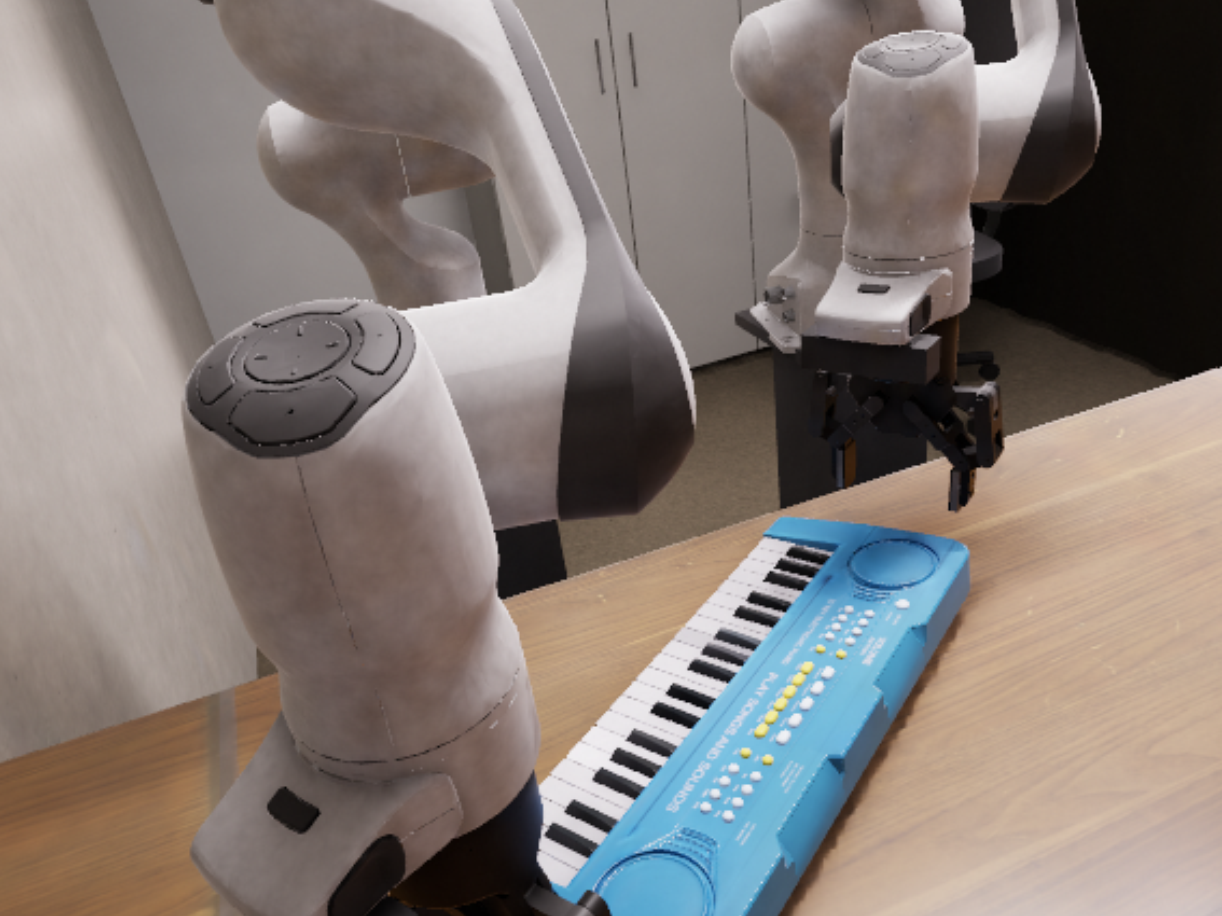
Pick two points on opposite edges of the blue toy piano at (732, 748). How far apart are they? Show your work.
Real size ≈ 16.4 cm
Endpoints: (629, 687), (840, 812)
Size in pixels = √((840 − 629)² + (812 − 687)²) = 245 px
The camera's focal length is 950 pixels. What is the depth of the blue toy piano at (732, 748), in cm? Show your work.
Distance from the camera = focal length × real size ÷ size in pixels = 950 × 16.4 ÷ 245 = 63.6 cm
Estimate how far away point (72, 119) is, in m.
1.986
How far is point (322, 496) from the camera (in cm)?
26.4
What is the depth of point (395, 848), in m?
0.317
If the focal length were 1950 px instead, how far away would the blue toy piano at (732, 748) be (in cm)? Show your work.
Distance from the camera = focal length × real size ÷ size in pixels = 1950 × 16.4 ÷ 245 = 130.5 cm
